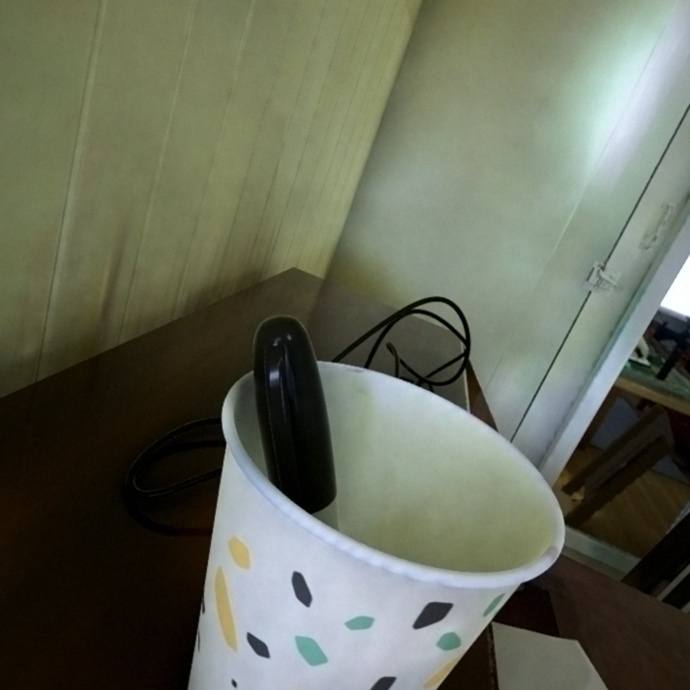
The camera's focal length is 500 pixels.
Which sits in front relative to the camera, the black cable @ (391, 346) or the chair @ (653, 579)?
The black cable.
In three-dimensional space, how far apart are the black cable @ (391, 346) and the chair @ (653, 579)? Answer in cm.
101.5 cm.
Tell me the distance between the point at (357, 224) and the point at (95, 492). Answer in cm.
99.1 cm.
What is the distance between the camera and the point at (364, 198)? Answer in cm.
113.0 cm.
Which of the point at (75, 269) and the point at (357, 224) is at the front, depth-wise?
The point at (75, 269).
